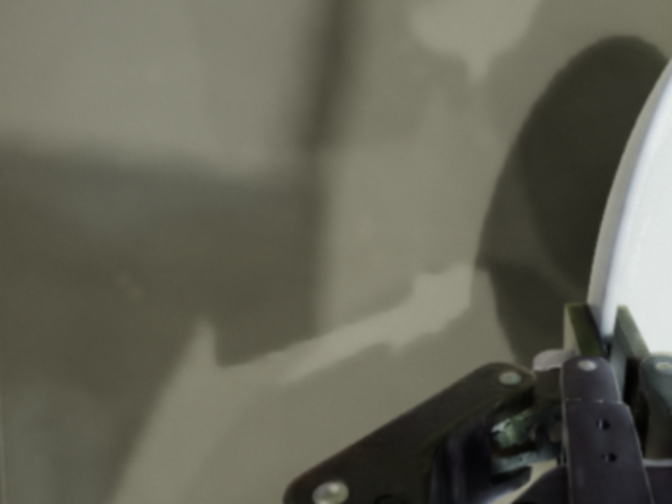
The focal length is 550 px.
Comparing the point at 29,355 and the point at 520,252, the smaller distance from the camera belongs to the point at 29,355.
Of the two, the point at 580,233 and the point at 107,156, the one nearest the camera is the point at 107,156.
Along the camera's viewing axis, the point at 564,273 is 23 cm out.
From the lens, the point at 454,215 is about 18 cm away.
Seen from the camera, the point at 650,77 lies at a depth of 24 cm.
